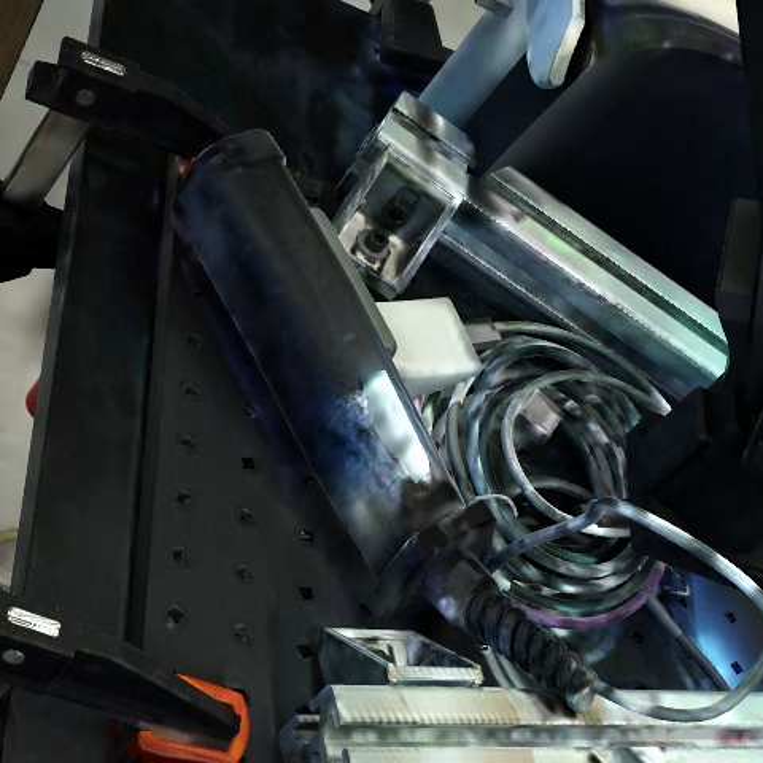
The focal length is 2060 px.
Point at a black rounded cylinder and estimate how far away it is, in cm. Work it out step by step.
Location: (396, 491)
Endpoints: (197, 156), (484, 643)
Span in the image = √((484 − 197)² + (643 − 156)²) = 565 px
Actual span ≈ 22.2 cm
Distance from the camera = focal length × actual span ÷ span in the image = 2060 × 22.2 ÷ 565 = 80.9 cm
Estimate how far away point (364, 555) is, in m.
0.764
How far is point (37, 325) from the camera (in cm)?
175.6
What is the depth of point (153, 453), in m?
0.767
